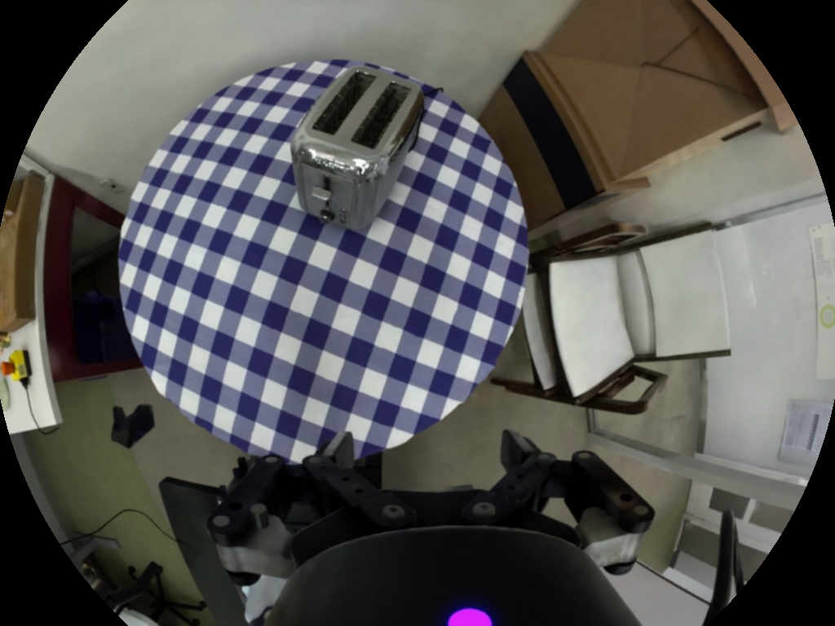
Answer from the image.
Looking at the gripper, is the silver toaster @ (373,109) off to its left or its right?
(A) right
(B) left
(B)
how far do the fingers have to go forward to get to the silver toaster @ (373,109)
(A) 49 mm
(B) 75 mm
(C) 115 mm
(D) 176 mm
(D)
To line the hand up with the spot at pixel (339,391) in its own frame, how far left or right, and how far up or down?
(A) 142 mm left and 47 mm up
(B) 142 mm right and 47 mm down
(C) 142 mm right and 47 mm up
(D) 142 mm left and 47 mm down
(D)
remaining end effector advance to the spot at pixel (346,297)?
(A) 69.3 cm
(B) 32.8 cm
(B)
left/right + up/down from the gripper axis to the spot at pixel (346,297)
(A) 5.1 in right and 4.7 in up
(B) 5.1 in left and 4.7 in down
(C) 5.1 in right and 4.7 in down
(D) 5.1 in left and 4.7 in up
(D)
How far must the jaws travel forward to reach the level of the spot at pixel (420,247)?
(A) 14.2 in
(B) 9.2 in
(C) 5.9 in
(A)
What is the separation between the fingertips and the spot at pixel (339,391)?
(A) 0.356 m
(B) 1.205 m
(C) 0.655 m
(A)
